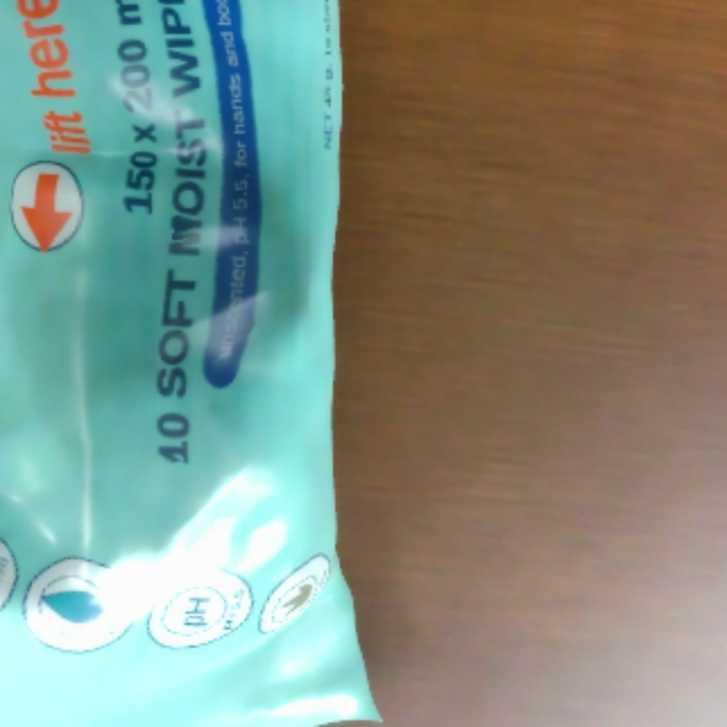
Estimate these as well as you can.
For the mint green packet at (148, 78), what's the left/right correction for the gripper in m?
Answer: 0.004m to the right
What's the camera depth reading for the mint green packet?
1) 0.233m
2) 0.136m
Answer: 2) 0.136m
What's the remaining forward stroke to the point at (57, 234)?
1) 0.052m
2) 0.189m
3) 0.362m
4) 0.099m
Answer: 1) 0.052m
